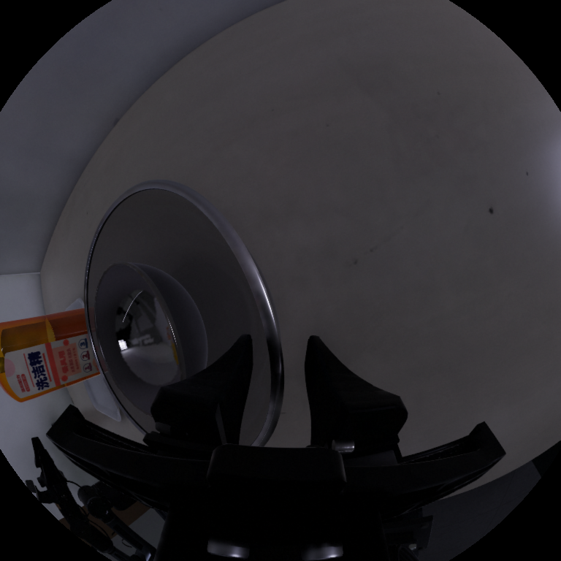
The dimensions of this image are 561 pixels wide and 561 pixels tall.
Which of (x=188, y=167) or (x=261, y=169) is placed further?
(x=188, y=167)

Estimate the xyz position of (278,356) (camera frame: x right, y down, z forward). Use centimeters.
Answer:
(-0.1, 3.3, 9.3)

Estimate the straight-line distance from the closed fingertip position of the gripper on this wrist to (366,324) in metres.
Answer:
0.070

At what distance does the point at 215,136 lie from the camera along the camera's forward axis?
0.189 meters

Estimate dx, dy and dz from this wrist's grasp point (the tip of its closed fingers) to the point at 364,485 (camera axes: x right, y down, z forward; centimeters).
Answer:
(1.6, 0.1, -9.3)

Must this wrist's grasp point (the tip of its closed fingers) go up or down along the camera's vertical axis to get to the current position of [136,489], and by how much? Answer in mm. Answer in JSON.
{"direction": "down", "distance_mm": 25}

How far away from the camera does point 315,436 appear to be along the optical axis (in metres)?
0.072

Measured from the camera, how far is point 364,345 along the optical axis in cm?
15.5

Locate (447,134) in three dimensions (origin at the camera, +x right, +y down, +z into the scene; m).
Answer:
(0.131, -0.114, 0.116)

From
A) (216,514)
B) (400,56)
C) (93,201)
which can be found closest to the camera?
(216,514)

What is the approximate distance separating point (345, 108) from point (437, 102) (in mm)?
83

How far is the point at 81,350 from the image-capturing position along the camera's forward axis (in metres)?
0.197

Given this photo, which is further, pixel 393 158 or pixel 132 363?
pixel 132 363

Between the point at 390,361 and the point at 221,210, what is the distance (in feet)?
0.616

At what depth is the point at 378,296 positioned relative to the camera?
5.87 inches

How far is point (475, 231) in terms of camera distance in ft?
0.387

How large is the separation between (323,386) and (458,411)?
163 mm

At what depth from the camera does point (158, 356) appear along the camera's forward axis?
0.204 metres

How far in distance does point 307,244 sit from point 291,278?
0.029m

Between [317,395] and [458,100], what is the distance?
0.804 feet

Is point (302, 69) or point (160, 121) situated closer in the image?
point (302, 69)

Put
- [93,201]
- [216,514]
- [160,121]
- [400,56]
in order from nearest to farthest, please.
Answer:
1. [216,514]
2. [400,56]
3. [160,121]
4. [93,201]

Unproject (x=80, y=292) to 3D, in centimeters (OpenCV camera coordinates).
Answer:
(-40.8, 2.5, 33.3)

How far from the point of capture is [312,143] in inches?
6.17

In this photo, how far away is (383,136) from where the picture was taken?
13.6 cm

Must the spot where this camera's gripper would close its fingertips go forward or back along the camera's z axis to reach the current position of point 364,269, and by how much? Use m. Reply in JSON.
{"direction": "forward", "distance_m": 0.030}

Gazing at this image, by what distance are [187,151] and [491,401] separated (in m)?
0.386
